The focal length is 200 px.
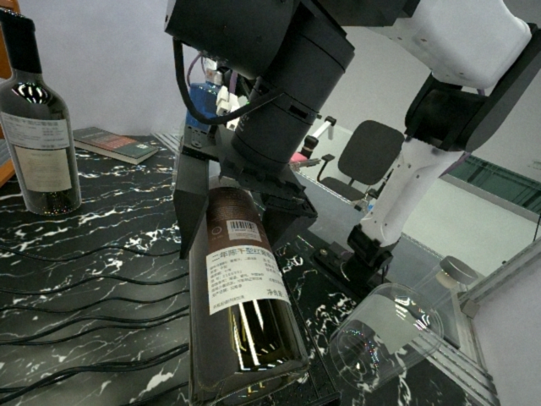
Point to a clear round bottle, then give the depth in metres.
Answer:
(373,342), 0.269 metres

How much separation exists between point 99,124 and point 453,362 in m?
1.15

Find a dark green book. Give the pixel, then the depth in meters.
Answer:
[95,141], 0.584 meters

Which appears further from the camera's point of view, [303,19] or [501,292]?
[501,292]

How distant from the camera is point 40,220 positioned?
1.169 feet

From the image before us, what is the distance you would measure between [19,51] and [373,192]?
1.22 m

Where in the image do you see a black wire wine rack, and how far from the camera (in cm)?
[25, 390], 13.4 cm

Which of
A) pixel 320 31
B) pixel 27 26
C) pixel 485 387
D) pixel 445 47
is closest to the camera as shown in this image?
pixel 320 31

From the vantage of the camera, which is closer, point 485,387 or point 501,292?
point 485,387

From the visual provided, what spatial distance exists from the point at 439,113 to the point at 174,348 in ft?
1.49

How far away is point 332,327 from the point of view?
37.8cm

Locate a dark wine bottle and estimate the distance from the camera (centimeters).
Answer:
(57,183), 34.7 centimeters

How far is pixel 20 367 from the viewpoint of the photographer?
0.21 metres

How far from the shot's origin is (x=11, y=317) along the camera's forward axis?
243mm

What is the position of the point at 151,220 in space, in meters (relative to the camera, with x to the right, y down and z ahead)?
(-0.258, 0.038, 0.443)

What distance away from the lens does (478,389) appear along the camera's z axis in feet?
1.25

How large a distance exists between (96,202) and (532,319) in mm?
934

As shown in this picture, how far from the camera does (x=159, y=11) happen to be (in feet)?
2.08

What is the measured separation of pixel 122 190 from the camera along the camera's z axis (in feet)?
1.60

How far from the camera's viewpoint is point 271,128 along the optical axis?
0.15 m

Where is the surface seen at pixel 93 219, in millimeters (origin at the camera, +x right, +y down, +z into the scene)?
(-342, 32, 394)
